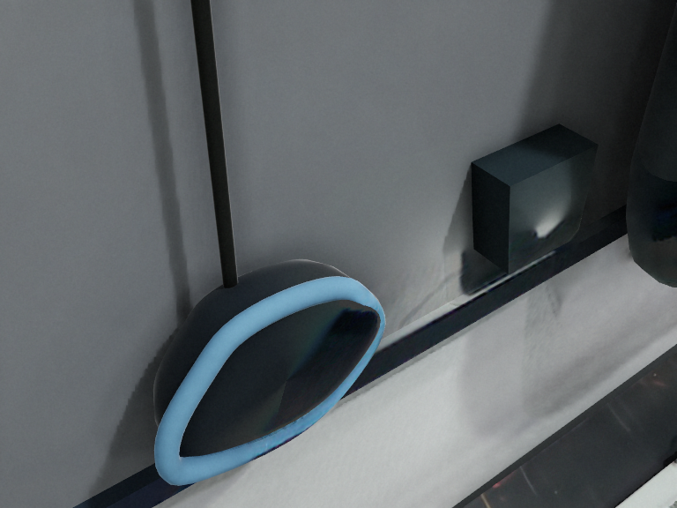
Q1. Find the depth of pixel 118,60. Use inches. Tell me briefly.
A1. 7 inches or so.

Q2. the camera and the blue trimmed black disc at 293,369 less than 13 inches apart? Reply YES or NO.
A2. YES.

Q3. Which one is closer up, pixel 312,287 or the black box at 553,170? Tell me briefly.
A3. Pixel 312,287 is closer.

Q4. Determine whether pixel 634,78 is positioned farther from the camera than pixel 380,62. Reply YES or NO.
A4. YES.

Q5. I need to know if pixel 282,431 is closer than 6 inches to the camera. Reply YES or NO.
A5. NO.

